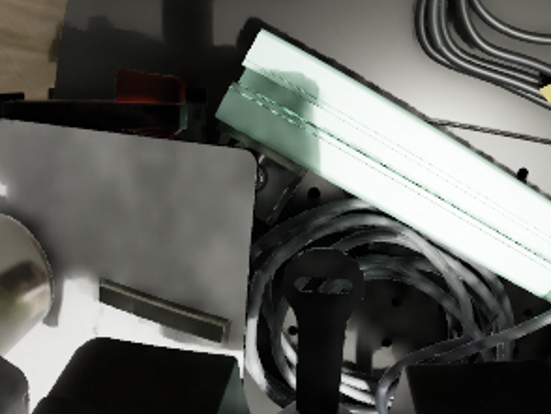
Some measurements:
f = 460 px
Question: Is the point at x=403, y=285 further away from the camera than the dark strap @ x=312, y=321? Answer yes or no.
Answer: yes

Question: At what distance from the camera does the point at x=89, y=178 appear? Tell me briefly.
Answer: Roughly 18.1 cm.

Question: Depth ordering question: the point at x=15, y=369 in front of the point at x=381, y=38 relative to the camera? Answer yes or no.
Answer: yes

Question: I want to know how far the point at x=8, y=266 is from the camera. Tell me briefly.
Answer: Roughly 16.7 cm from the viewpoint.

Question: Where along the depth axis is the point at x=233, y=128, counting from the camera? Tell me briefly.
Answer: Approximately 17.7 cm.

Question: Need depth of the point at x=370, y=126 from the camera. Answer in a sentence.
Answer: It's 16.7 cm away.

